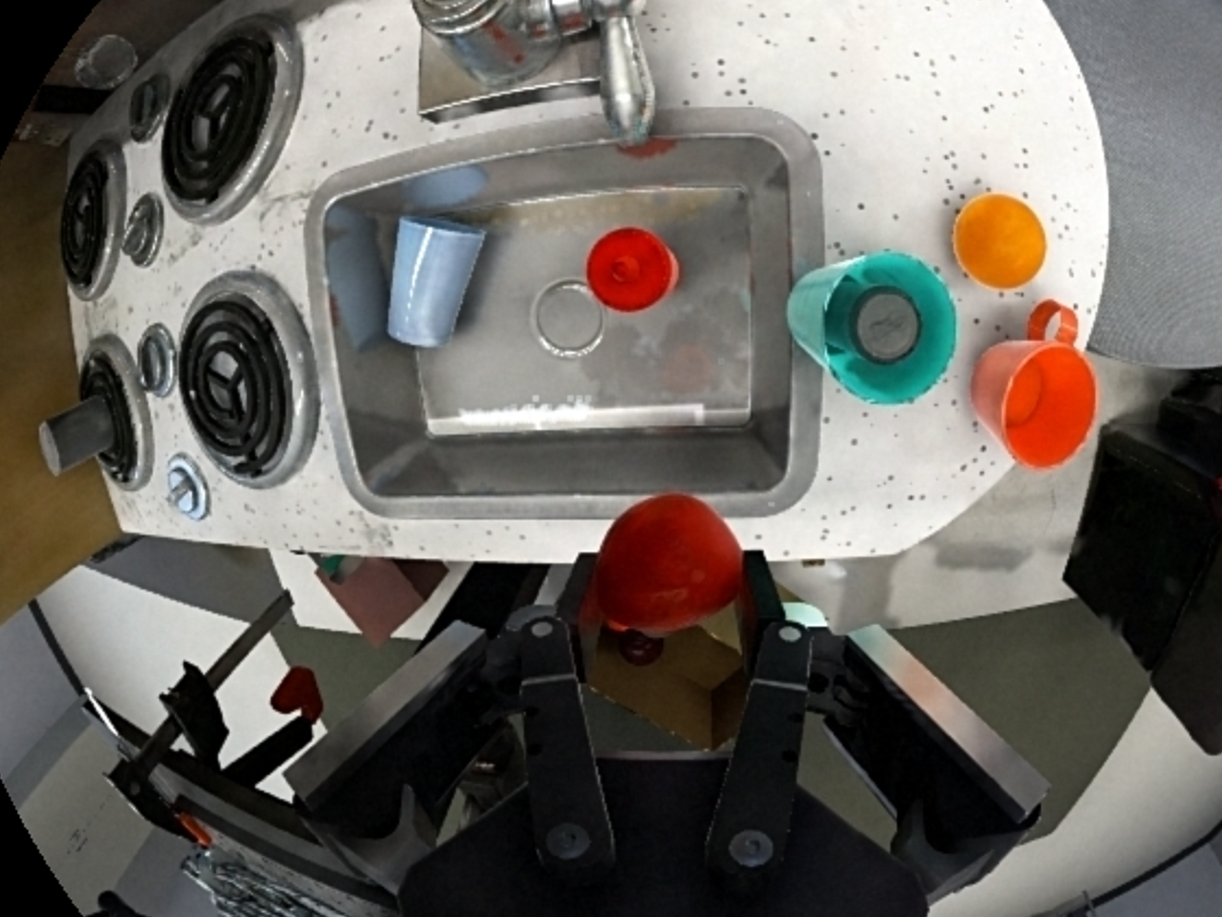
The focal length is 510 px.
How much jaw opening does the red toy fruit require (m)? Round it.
Maybe 0.04 m.
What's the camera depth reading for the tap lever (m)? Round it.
The tap lever sits about 0.14 m away.
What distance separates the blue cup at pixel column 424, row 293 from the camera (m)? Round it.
0.23 m from the camera.
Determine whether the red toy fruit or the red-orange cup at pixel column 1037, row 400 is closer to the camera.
That's the red toy fruit.
